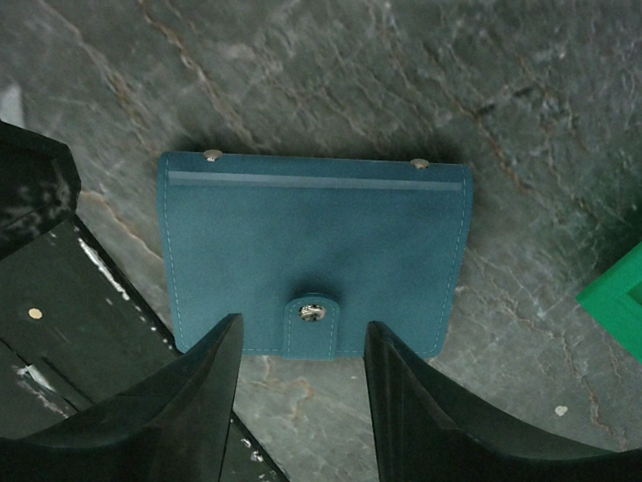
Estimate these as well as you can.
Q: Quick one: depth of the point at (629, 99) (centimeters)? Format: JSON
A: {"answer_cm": 15.2}
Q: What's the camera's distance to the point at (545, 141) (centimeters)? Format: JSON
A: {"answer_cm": 15.9}
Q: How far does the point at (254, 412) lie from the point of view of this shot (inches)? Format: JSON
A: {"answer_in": 8.7}
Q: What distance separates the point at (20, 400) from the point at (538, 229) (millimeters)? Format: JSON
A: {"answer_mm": 246}
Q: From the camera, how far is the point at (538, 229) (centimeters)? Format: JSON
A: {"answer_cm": 17.6}
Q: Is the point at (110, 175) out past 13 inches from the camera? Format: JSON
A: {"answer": false}
